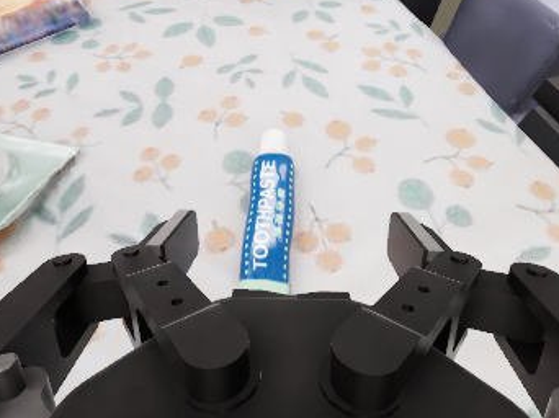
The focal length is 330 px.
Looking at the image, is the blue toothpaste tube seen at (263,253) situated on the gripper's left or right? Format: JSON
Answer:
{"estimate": "left"}
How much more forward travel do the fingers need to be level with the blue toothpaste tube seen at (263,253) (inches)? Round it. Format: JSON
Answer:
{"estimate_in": 3}
